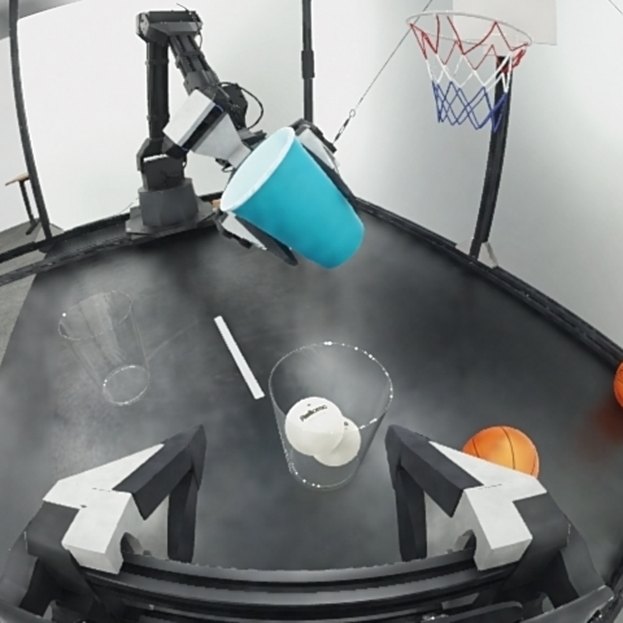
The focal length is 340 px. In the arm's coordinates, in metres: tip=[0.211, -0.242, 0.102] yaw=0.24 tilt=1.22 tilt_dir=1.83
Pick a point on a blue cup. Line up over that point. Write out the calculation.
Blue cup: at (306, 201)
Where the gripper would land: (299, 516)
Gap right in the image ≈ 0.011 m
Gap up in the image ≈ 0.170 m
Image right, in the arm's axes = (cos(yaw), sin(yaw)) = (cos(0.24), sin(0.24)) = (0.971, 0.238)
Image up, in the arm's axes = (-sin(yaw), cos(yaw)) = (-0.238, 0.971)
Move = gap right × image right + gap up × image up = 0.011 × (0.971, 0.238) + 0.170 × (-0.238, 0.971) = (-0.030, 0.168) m
New position = tip + move = (0.211, -0.242) + (-0.030, 0.168) = (0.181, -0.074) m
Length of the move = √((-0.030)² + 0.168²) = 0.171 m
Lined up to begin with (within 0.02 m)? 0.171 ≥ 0.02, so no
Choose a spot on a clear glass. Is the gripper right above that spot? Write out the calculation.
Clear glass: at (108, 347)
Where the gripper would land: (299, 516)
Gap right in the image ≈ -0.159 m
Gap up in the image ≈ 0.101 m
Image right, in the arm's axes = (cos(yaw), sin(yaw)) = (cos(0.24), sin(0.24)) = (0.971, 0.238)
Image up, in the arm's axes = (-sin(yaw), cos(yaw)) = (-0.238, 0.971)
Move = gap right × image right + gap up × image up = -0.159 × (0.971, 0.238) + 0.101 × (-0.238, 0.971) = (-0.178, 0.060) m
New position = tip + move = (0.211, -0.242) + (-0.178, 0.060) = (0.033, -0.182) m
Length of the move = √((-0.178)² + 0.060²) = 0.188 m
Lined up (within 0.02 m)? 0.188 ≥ 0.02, so no
